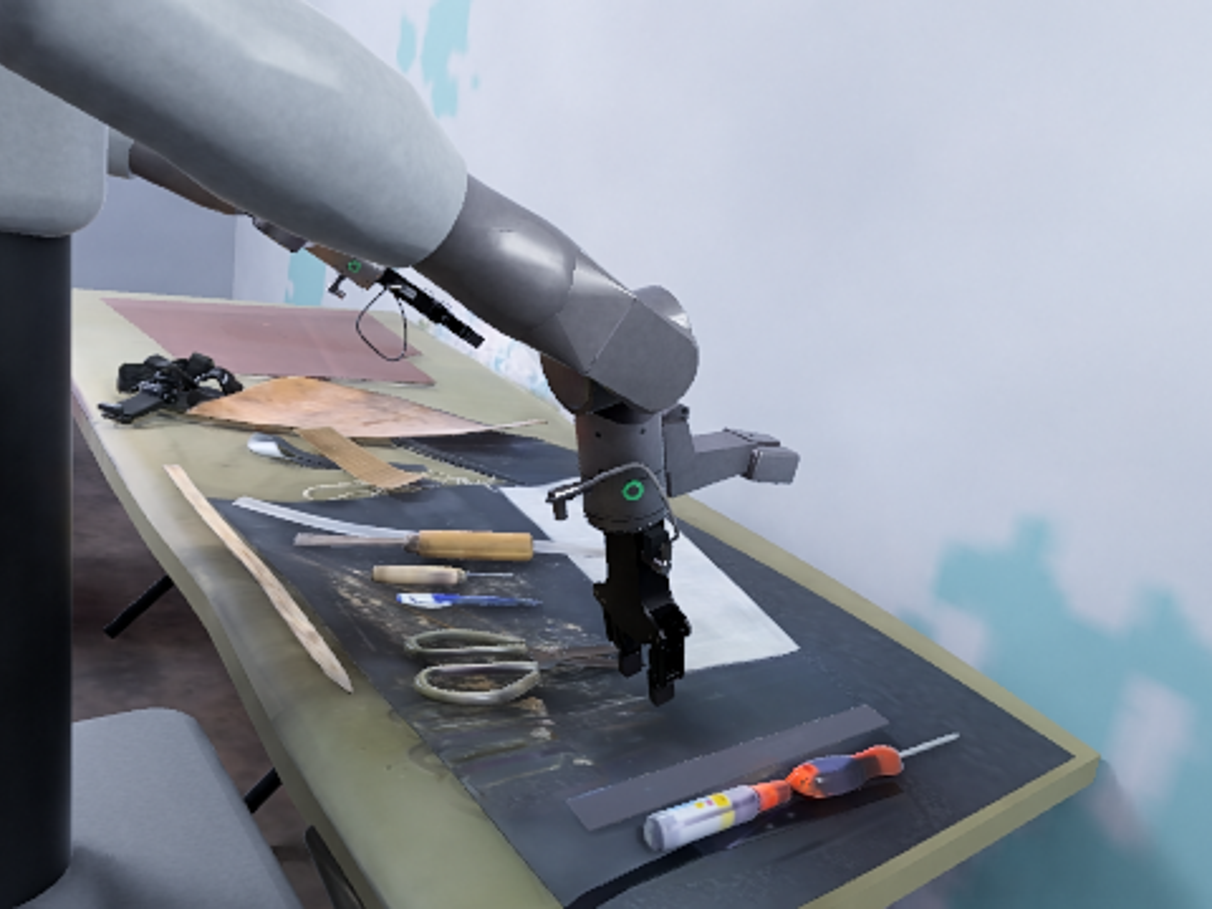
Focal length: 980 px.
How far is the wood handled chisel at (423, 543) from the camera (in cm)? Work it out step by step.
Physical span ≈ 24.7 cm
Edge pixels: (295, 538), (532, 548)
Span in pixels = √((532 − 295)² + (548 − 538)²) = 237 px
Distance = focal length × physical span / span in pixels = 980 × 24.7 / 237 = 102.1 cm
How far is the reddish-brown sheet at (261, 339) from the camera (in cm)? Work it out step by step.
Physical span ≈ 48.7 cm
Edge pixels: (146, 334), (416, 348)
Span in pixels = √((416 − 146)² + (348 − 334)²) = 270 px
Distance = focal length × physical span / span in pixels = 980 × 48.7 / 270 = 176.8 cm
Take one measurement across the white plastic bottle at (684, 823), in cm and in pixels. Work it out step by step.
Physical span ≈ 9.1 cm
Edge pixels: (643, 837), (757, 799)
Span in pixels = √((757 − 643)² + (837 − 799)²) = 120 px
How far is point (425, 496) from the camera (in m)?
1.254
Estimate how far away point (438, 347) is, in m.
2.093
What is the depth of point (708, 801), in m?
0.702
